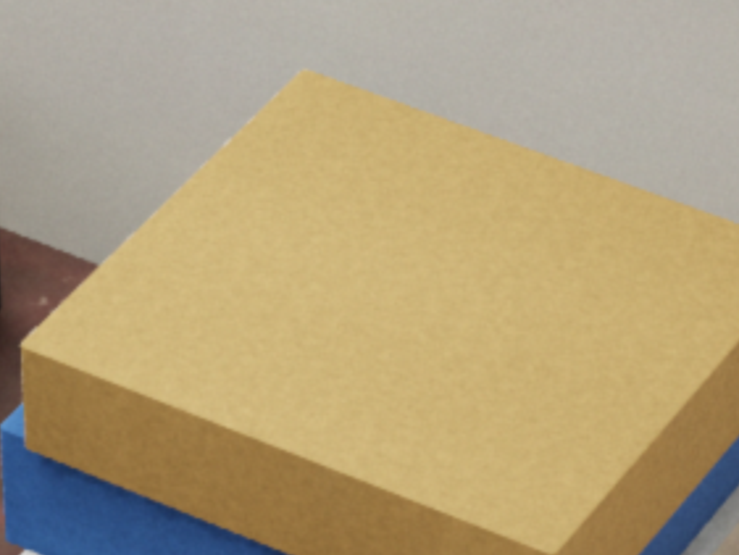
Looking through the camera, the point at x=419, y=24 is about 202 centimeters away.
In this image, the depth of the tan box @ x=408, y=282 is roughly 168 centimeters.
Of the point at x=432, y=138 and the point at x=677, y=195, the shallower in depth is the point at x=432, y=138.
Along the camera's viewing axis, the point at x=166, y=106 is 208 centimeters out.
